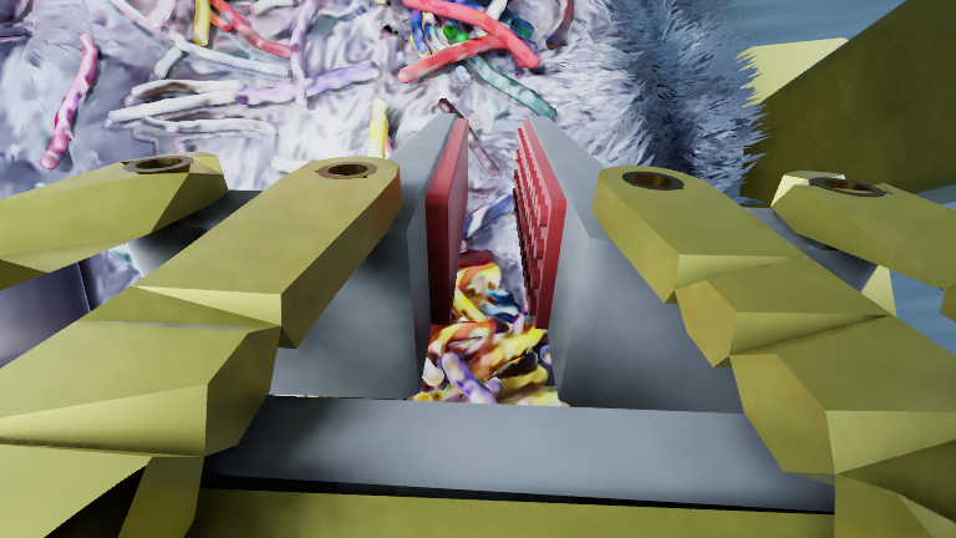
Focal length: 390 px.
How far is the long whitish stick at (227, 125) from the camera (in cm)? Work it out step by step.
Real span: about 6.8 cm
Endpoints: (142, 124), (274, 127)
Span in the image = sqrt((274 - 142)^2 + (127 - 124)^2) = 132 px
Depth = focal length * real span / span in the image = 390 * 6.8 / 132 = 20.1 cm
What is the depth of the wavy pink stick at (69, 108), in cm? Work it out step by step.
Real span: about 7.4 cm
Endpoints: (50, 169), (93, 38)
Span in the image = sqrt((93 - 50)^2 + (169 - 38)^2) = 138 px
Depth = focal length * real span / span in the image = 390 * 7.4 / 138 = 20.9 cm
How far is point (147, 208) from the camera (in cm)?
3.5
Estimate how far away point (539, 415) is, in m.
0.02
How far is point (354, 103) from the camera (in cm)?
20.7
